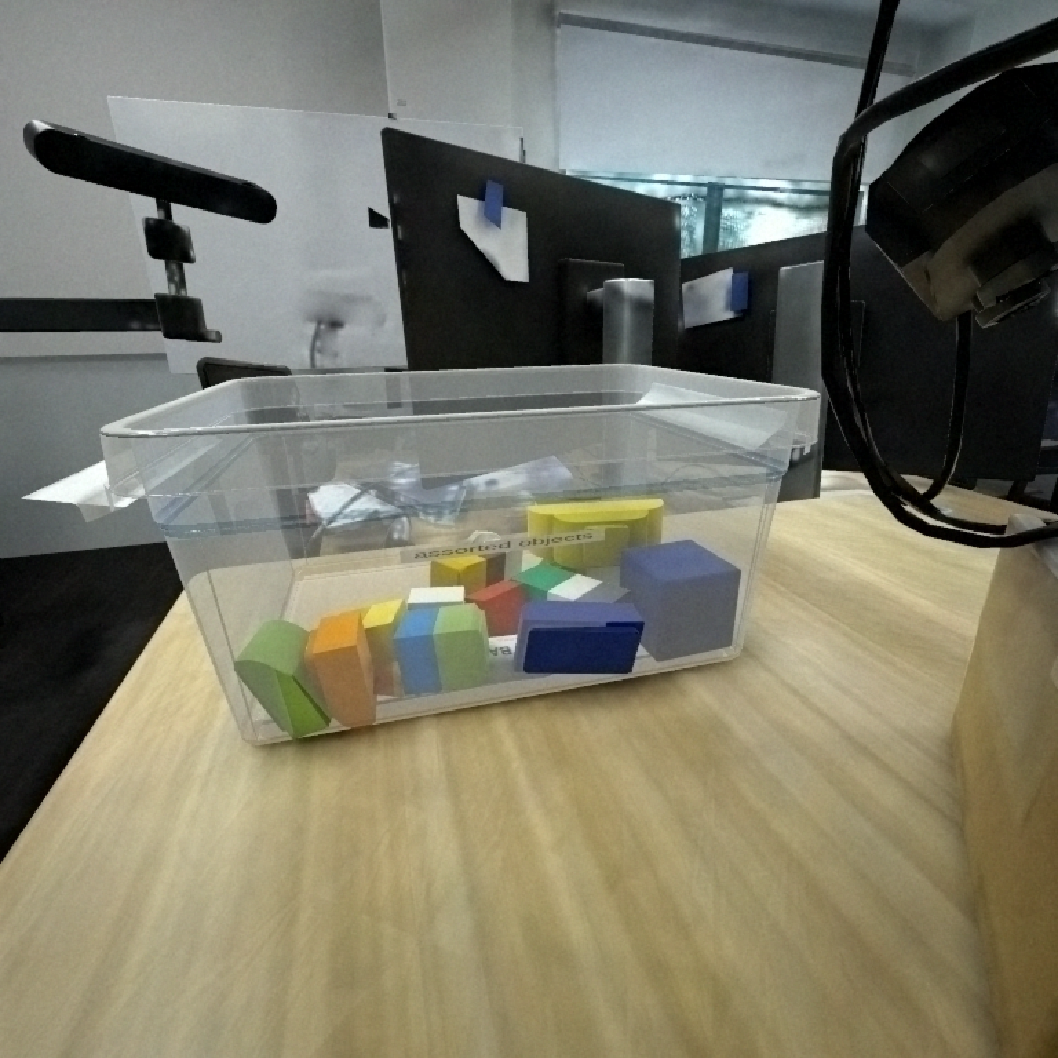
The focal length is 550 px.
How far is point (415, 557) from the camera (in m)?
0.238
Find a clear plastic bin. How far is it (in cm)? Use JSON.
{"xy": [280, 515], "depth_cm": 21.7}
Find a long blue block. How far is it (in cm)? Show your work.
Pixel: (562, 655)
Endpoints: (526, 647), (637, 647)
Size in the image = 637 − 526 = 111 px
Actual size ≈ 5.9 cm
Distance from the camera = focal length × actual size / size in the image = 550 × 5.9 / 111 = 29.2 cm
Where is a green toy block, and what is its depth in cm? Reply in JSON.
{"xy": [295, 703], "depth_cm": 25.0}
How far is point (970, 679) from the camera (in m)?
0.240
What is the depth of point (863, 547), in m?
0.474
